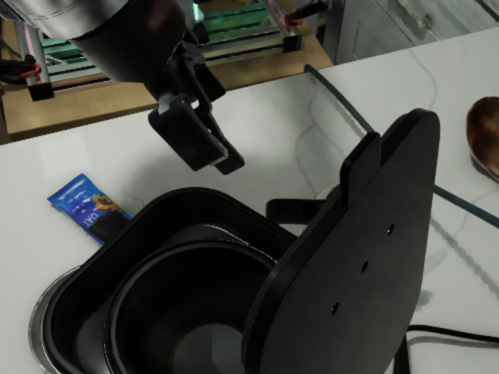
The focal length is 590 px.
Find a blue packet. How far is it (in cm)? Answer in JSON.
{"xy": [111, 215], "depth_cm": 64.4}
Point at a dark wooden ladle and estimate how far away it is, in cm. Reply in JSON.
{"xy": [491, 131], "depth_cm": 74.5}
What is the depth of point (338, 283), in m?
0.193
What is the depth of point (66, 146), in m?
0.718
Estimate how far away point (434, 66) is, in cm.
86.4
